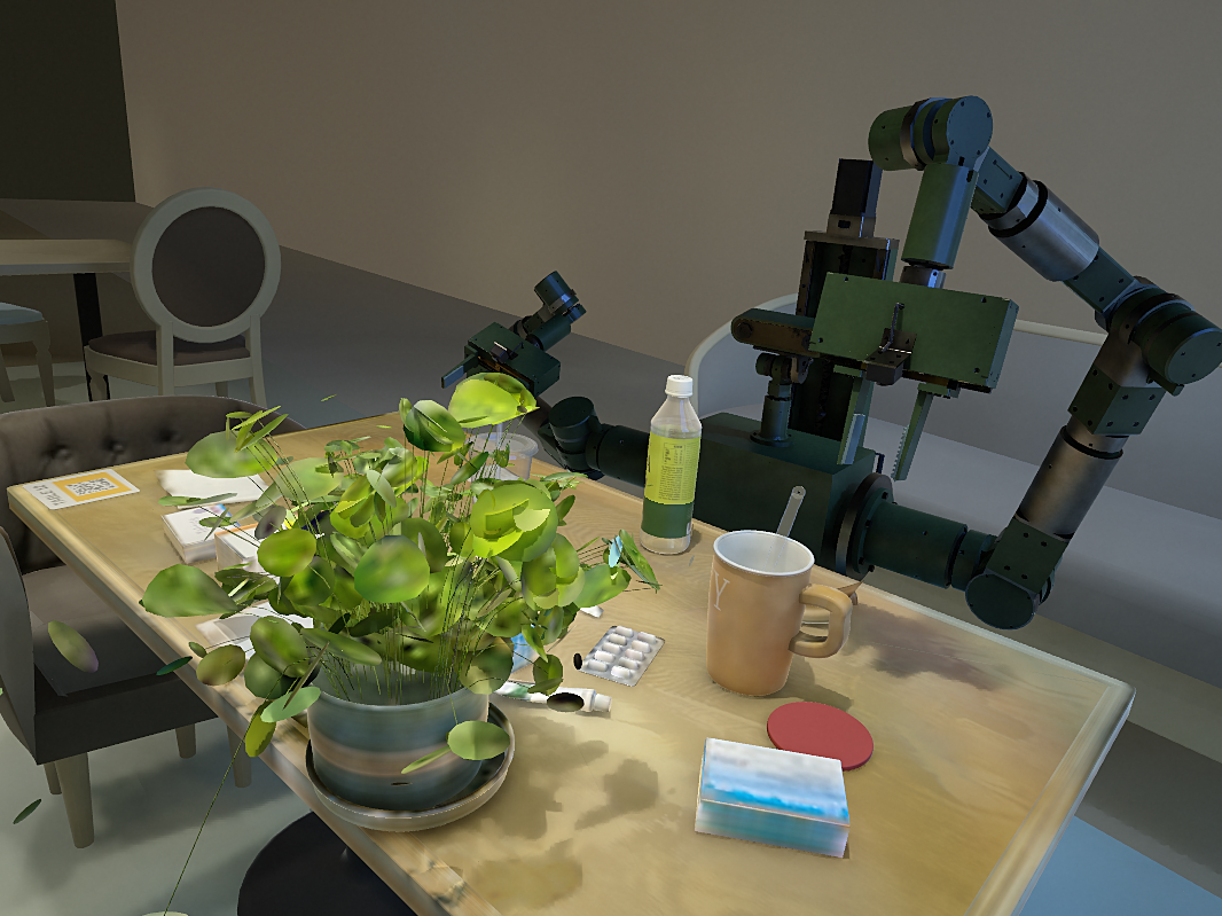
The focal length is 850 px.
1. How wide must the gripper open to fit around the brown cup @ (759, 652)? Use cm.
About 12.3cm, judging by the image.
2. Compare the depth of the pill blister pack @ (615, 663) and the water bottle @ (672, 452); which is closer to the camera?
The nearer one is the pill blister pack.
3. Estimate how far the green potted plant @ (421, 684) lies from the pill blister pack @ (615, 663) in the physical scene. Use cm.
They're about 25.2cm apart.
